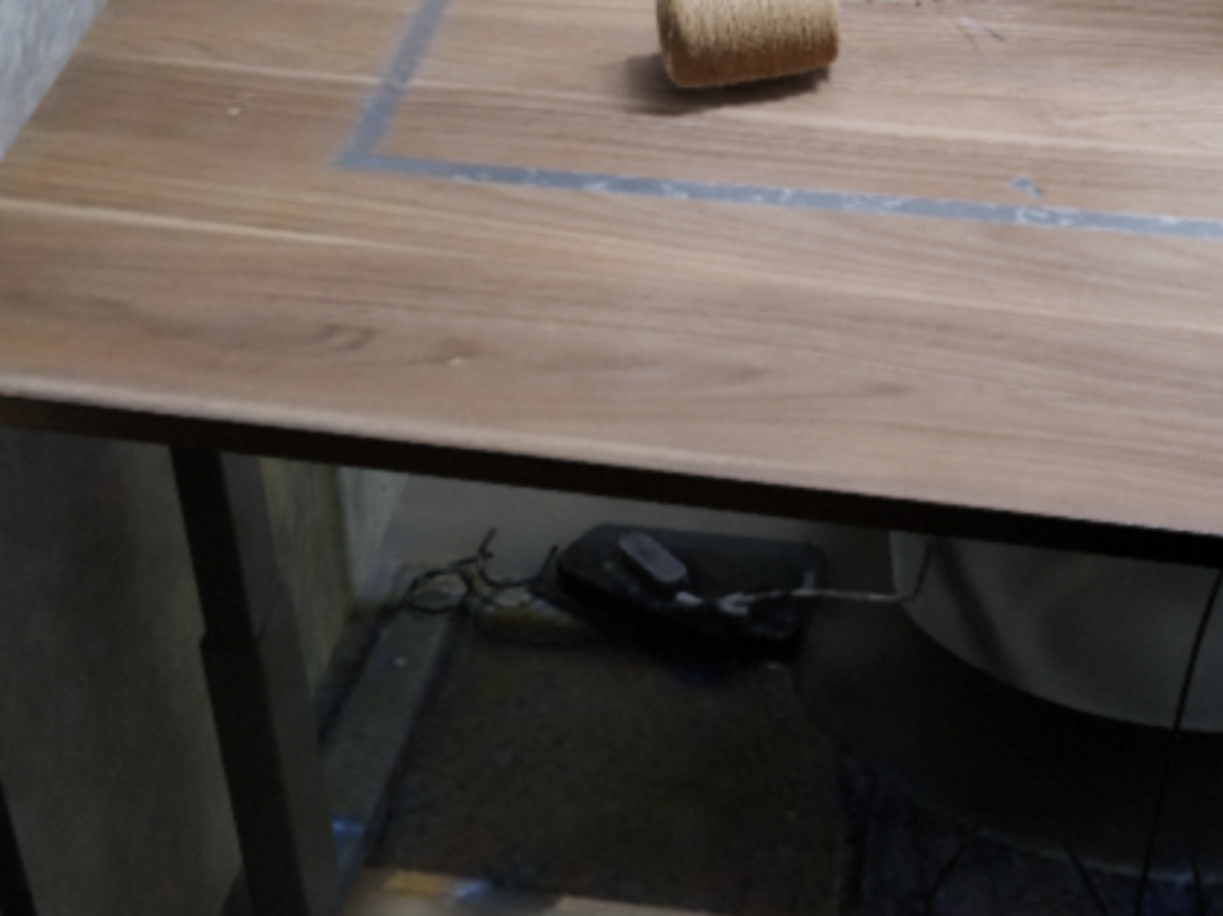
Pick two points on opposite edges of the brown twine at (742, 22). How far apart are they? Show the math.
True size: about 11.7 cm
Edges: (660, 34), (837, 9)
Apparent size = sqrt((837 - 660)^2 + (34 - 9)^2) = 179 px
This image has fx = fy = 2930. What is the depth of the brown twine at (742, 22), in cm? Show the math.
Distance = focal length * true size / apparent size = 2930 * 11.7 / 179 = 191.5 cm
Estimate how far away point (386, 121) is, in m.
1.869
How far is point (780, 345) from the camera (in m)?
1.668
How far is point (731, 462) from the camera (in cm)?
159.1
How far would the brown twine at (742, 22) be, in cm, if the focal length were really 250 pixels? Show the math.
Distance = focal length * true size / apparent size = 250 * 11.7 / 179 = 16.3 cm
